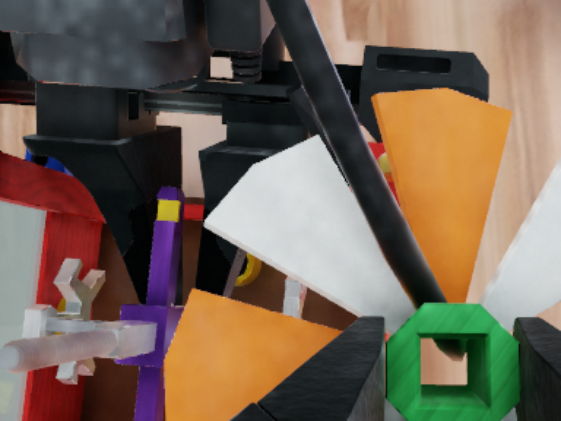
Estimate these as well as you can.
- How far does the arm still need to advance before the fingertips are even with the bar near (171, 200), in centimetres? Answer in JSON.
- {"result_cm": 10.9}
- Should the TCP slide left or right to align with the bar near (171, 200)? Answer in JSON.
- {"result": "left"}
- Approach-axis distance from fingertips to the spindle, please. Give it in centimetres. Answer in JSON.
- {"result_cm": 7.2}
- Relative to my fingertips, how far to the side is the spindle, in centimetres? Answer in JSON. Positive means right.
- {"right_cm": -7.3}
